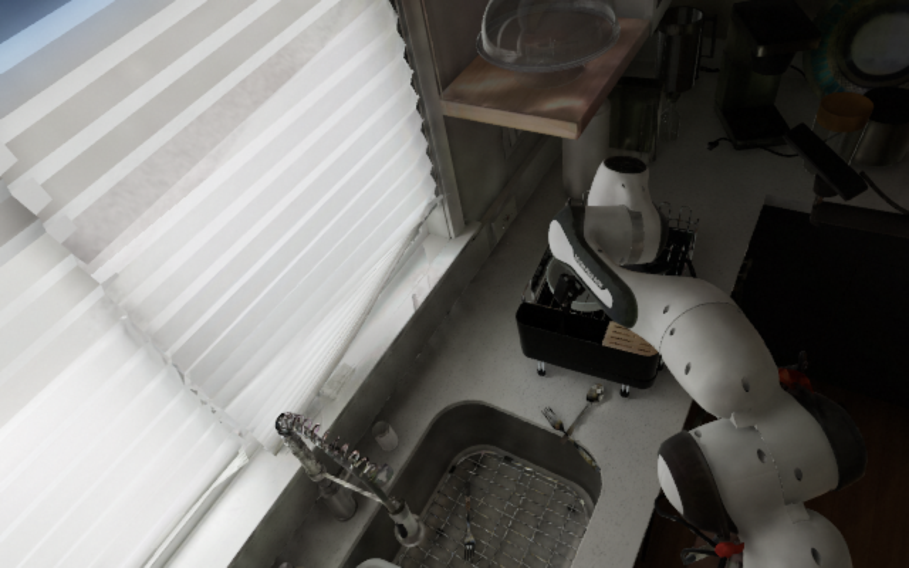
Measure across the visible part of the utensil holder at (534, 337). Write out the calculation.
Physical size ≈ 29.1 cm
Edge pixels: (517, 323), (658, 360)
Size in pixels = √((658 - 517)² + (360 - 323)²) = 146 px
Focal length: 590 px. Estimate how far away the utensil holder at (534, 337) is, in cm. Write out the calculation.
Distance = focal length · physical size / size in pixels = 590 · 29.1 / 146 = 117.6 cm
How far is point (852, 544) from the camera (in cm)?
184.3
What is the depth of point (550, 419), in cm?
130.1
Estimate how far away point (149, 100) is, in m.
0.753
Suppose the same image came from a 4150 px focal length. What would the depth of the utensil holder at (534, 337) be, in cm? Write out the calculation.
Distance = focal length · physical size / size in pixels = 4150 · 29.1 / 146 = 827.2 cm
